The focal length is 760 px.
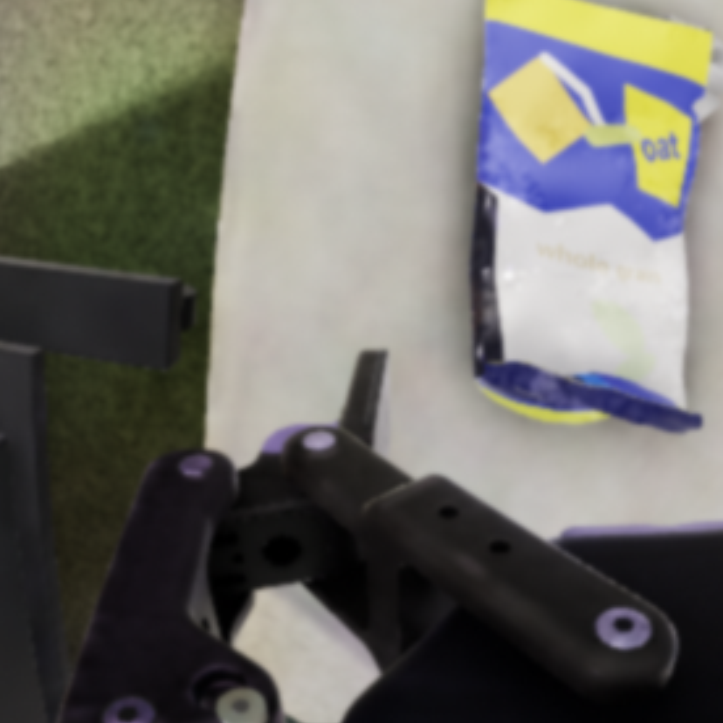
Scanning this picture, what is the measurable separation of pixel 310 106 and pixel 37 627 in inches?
19.95

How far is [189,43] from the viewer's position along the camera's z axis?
0.618 m

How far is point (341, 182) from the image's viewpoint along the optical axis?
7.84 inches

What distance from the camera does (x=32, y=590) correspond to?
0.532 metres

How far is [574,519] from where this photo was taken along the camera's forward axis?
0.218 metres

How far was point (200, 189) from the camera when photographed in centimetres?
65.1

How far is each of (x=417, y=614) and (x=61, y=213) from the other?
0.664 meters

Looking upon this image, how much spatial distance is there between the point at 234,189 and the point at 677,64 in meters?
0.123

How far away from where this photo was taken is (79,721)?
6.8 cm

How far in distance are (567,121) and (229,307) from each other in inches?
4.11

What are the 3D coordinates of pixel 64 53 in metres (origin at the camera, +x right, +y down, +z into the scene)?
(-0.282, -0.280, 0.631)

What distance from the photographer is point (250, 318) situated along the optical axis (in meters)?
0.212

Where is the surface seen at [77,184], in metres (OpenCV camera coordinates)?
(-0.267, -0.160, 0.662)

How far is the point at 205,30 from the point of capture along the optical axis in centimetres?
61.3
